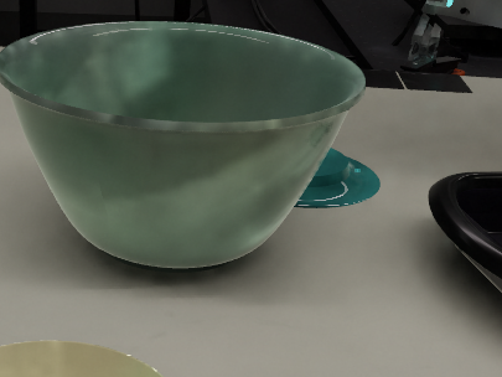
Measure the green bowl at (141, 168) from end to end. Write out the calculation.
Physical span ~ 13.0 cm
Edge pixels: (29, 146), (330, 146)
Span in the image = 330 - 29 = 301 px
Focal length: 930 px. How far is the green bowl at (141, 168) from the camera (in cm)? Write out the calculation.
Distance = focal length * physical span / span in the image = 930 * 13.0 / 301 = 40.2 cm
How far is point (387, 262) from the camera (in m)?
0.460
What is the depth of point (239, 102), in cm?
49.6
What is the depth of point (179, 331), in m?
0.395
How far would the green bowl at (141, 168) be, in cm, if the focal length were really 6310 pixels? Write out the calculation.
Distance = focal length * physical span / span in the image = 6310 * 13.0 / 301 = 272.5 cm
